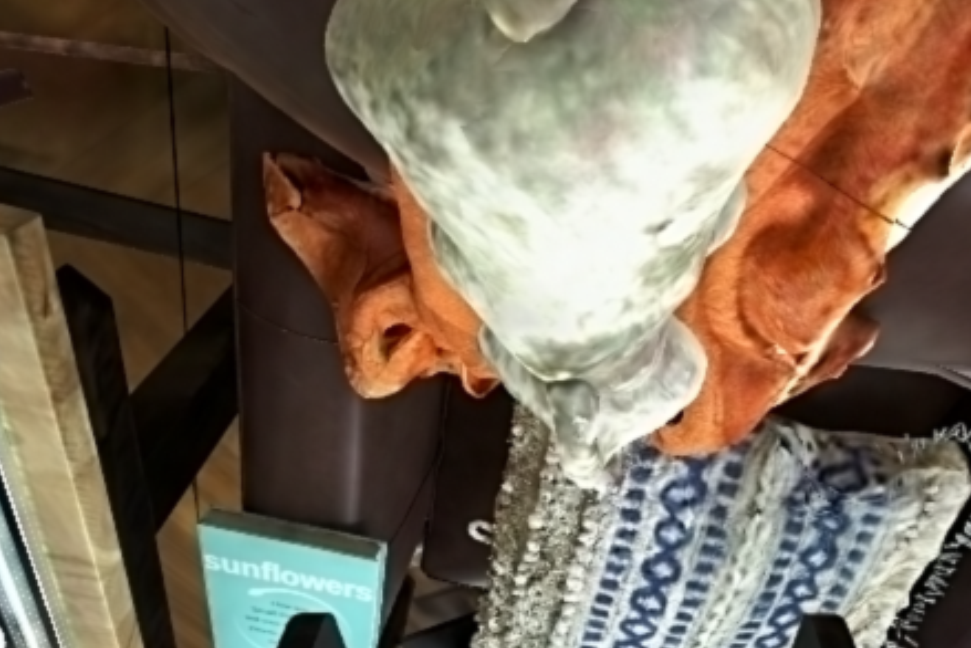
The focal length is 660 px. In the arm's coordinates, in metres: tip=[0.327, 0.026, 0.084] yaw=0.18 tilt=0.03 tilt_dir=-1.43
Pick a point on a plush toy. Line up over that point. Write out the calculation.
Plush toy: at (556, 25)
Going straight down, the gripper lands at: (574, 389)
Offset right in the picture ~ -0.002 m
Offset up in the picture ~ 0.094 m
Picture right, in the arm's axes = (cos(yaw), sin(yaw)) = (cos(0.18), sin(0.18)) = (0.984, 0.179)
Picture up, in the arm's axes = (-sin(yaw), cos(yaw)) = (-0.179, 0.984)
Move = offset right * picture right + offset up * picture up = -0.002 * (0.984, 0.179) + 0.094 * (-0.179, 0.984) = (-0.019, 0.092) m
Goal = tip + move = (0.327, 0.026) + (-0.019, 0.092) = (0.308, 0.118) m
Distance to move = sqrt((-0.019)**2 + 0.092**2) = 0.094 m
Lined up before the move (within 0.02 m)? 0.094 >= 0.02, so no
